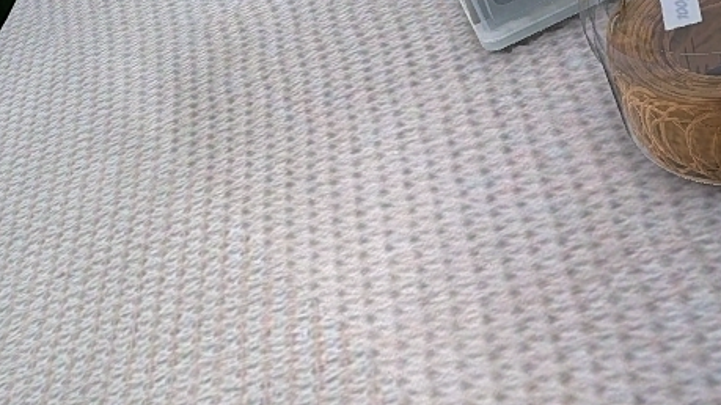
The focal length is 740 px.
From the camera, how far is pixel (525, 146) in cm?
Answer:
31.9
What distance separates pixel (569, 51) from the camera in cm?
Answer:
34.1
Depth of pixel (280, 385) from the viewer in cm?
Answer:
30.1
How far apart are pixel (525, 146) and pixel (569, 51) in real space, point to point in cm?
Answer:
5.7
